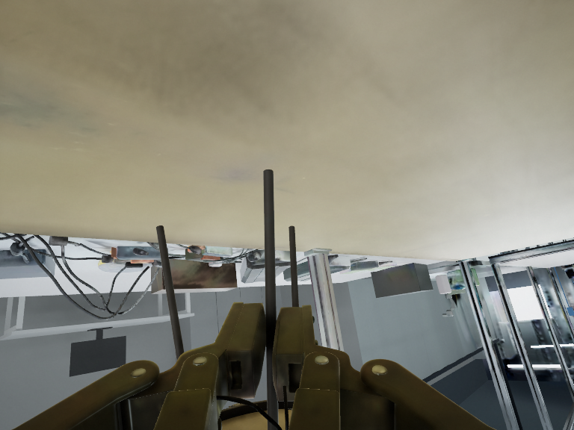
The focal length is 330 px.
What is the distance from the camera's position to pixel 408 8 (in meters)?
0.20

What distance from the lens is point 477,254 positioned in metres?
1.59

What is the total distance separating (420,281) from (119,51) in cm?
168.9

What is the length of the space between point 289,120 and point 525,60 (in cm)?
19.0

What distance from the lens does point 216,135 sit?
0.976 feet

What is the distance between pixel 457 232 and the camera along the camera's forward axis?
3.070ft

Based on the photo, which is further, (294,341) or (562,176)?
(562,176)

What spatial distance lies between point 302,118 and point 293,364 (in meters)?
0.22

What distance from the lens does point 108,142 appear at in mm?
286

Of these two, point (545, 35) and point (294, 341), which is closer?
point (294, 341)

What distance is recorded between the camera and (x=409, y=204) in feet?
1.97

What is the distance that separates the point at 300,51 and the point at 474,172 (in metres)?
0.38

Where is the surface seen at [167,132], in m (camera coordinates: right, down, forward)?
(-0.103, -0.071, 0.283)

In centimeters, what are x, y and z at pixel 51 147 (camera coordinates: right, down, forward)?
(-20.0, -5.8, 28.1)

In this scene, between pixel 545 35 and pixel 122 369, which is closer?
pixel 122 369

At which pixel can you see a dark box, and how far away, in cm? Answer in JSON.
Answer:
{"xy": [410, 275], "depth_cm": 164.3}

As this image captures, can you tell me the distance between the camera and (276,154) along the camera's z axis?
1.142 ft

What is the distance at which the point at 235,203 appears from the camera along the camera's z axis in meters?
0.47
